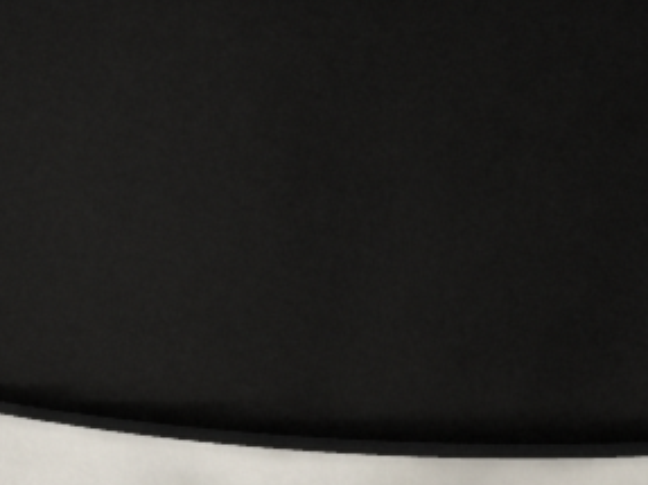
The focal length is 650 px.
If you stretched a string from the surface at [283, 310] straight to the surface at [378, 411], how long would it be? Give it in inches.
Approximately 1.0 in.
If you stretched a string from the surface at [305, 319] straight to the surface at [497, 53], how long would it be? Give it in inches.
Approximately 2.4 in.
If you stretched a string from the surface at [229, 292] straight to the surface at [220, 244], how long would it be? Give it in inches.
Approximately 0.4 in.
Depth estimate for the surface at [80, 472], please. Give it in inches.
Approximately 5.2 in.
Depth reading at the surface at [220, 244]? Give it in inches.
Approximately 4.8 in.
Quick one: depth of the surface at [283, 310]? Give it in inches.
Approximately 4.8 in.
